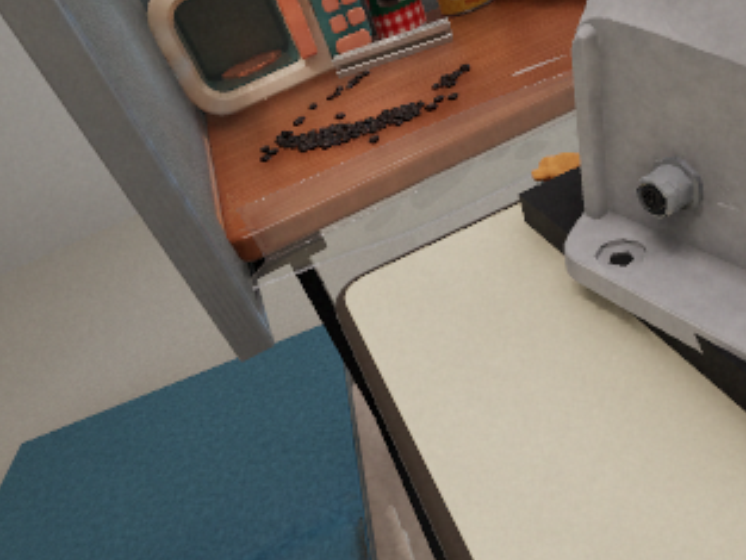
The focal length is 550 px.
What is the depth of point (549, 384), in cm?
18.5
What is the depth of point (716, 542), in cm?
13.2
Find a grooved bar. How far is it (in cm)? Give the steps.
Location: (418, 39)
Edge pixels: (336, 67), (450, 29)
Size in pixels = sqrt((450 - 336)**2 + (67 - 29)**2) = 120 px
True size ~ 13.1 cm
Depth = focal length * true size / size in pixels = 550 * 13.1 / 120 = 60.0 cm
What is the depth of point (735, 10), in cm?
13.1
